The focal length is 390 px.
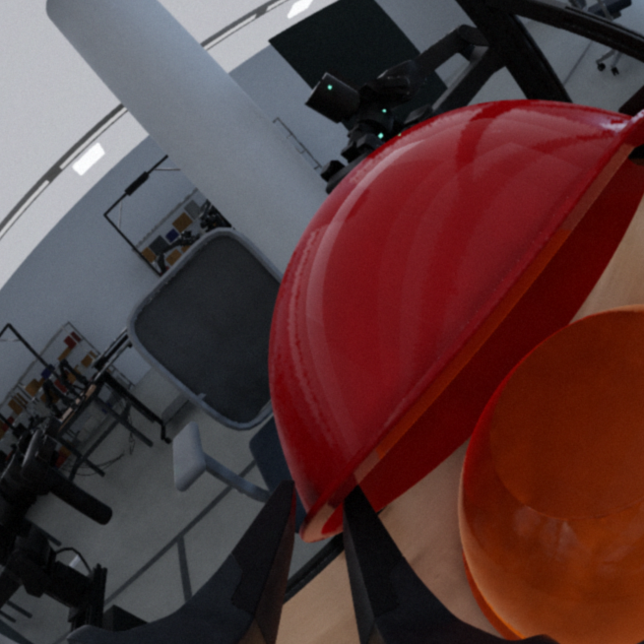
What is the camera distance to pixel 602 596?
0.094 m

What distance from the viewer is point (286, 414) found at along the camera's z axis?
12.8cm

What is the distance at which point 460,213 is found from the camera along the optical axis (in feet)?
0.281

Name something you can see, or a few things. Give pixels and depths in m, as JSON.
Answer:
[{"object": "chair", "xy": [176, 329], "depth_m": 1.157}, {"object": "red bowl", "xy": [437, 297], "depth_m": 0.082}]

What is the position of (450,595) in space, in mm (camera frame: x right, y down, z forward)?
(79, 178, 201)

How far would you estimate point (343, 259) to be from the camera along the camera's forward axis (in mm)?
109

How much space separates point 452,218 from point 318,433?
0.067 metres

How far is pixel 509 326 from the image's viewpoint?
282 mm

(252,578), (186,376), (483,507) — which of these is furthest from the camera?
(186,376)

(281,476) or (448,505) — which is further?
(281,476)

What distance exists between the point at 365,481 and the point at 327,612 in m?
0.131

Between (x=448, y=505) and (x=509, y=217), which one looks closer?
(x=509, y=217)

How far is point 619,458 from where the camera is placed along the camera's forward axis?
4.28 inches

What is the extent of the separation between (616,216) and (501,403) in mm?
143

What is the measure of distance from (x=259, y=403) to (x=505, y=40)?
1.167m

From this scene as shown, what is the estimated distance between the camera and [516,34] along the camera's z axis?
0.884ft

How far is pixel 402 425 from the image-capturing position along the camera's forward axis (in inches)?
3.11

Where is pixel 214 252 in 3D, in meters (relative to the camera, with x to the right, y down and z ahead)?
(-0.338, -0.211, 1.180)
